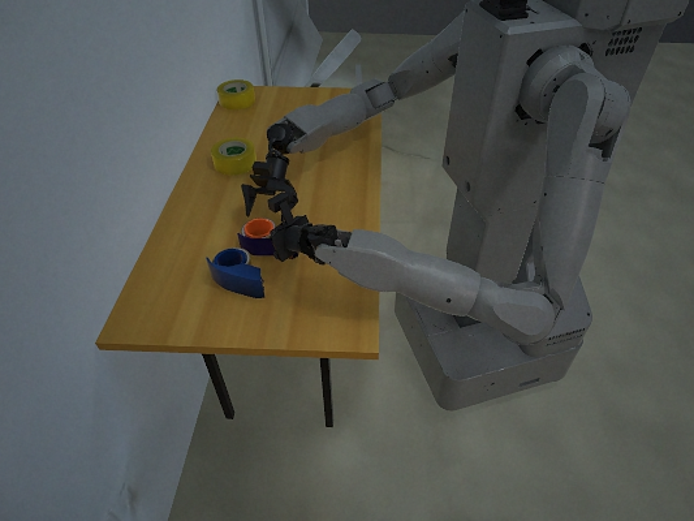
How far away does pixel (550, 31) sit from the point where this was shot? The depth is 0.96 metres.
I wonder if the yellow tape roll at (231, 153) is further away from the camera than the blue tape dispenser at (233, 261). True or false? true
How far is the yellow tape roll at (231, 153) from the blue tape dispenser at (233, 261)? It's about 0.49 metres.
How far away from the viewer does pixel (422, 89) sit? Somewhere near 1.45 metres.
Seen from the camera, which is farther off, pixel (235, 146) or pixel (455, 112)? Probably pixel (235, 146).
How far from the camera would you say pixel (452, 255) is? Depth: 1.56 metres.
Give an estimate of the distance between pixel (550, 31) and pixel (455, 112). Roughly 0.29 metres.
